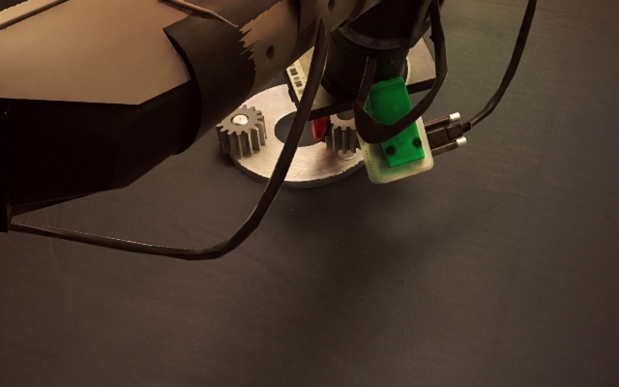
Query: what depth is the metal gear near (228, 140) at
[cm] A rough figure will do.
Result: 62 cm
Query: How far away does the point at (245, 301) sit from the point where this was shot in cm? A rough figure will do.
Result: 53 cm
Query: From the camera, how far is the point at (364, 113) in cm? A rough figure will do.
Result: 46 cm
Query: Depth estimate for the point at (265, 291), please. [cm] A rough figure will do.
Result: 54 cm
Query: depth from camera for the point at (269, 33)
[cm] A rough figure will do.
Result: 27 cm
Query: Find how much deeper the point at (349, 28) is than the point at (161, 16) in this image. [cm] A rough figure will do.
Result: 20 cm
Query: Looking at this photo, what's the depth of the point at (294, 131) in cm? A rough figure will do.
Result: 30 cm
